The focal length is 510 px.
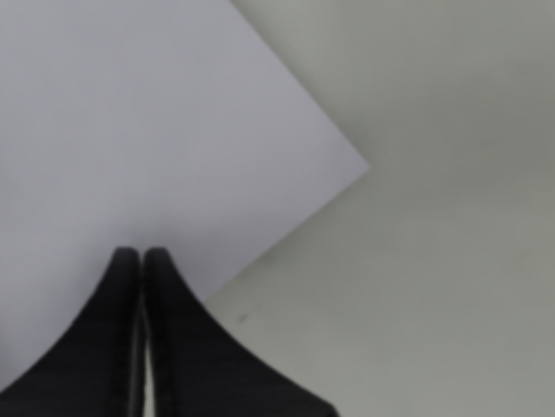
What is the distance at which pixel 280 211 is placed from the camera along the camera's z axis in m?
0.139

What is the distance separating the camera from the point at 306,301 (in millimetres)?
157

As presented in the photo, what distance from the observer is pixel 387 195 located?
14.7 centimetres

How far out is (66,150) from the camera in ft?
0.390

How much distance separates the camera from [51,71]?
0.110 metres

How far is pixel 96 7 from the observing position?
0.106 meters

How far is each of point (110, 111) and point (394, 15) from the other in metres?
0.072

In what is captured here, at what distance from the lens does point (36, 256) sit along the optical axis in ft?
0.424

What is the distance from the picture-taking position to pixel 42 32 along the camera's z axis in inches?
4.16

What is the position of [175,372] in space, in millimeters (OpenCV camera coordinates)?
(-15, 23, 73)

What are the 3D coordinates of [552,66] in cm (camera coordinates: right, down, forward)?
(6.3, -3.6, 14.2)

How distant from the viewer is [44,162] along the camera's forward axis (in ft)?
0.390

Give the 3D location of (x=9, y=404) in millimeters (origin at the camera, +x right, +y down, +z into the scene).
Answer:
(-35, 25, 61)
